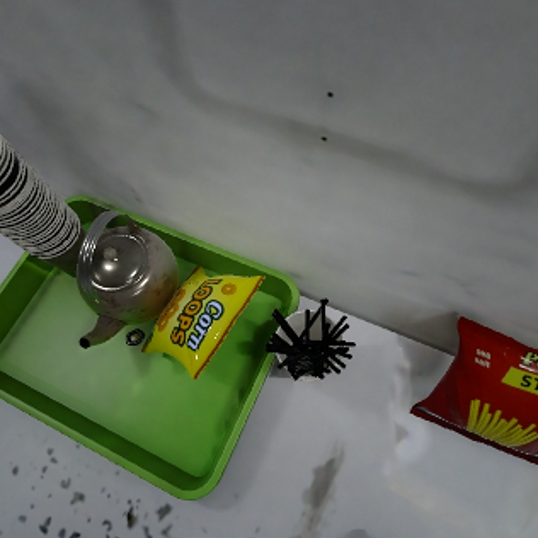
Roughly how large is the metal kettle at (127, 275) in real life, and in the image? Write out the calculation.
Physical span ≈ 13.1 cm
Edge pixels: (127, 214), (127, 324)
Apparent span = 324 - 214 = 110 px
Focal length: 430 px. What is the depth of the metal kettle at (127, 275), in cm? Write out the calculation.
Depth = focal length · physical span / apparent span = 430 · 13.1 / 110 = 51.2 cm
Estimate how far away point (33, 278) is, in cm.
58.2
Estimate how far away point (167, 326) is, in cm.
49.0
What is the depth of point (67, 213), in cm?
49.6
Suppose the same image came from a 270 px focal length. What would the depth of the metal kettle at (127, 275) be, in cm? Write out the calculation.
Depth = focal length · physical span / apparent span = 270 · 13.1 / 110 = 32.2 cm
